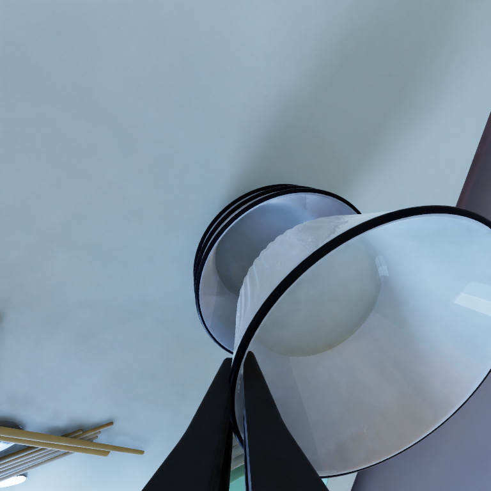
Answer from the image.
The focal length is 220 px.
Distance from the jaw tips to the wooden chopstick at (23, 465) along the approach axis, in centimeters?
The wooden chopstick at (23, 465) is 7 centimeters ahead.

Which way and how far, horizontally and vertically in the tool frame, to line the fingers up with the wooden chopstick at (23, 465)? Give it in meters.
Move 0.21 meters left and 0.20 meters down.

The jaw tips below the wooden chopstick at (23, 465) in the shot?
No.

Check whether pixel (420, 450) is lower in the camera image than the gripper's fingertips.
Yes.

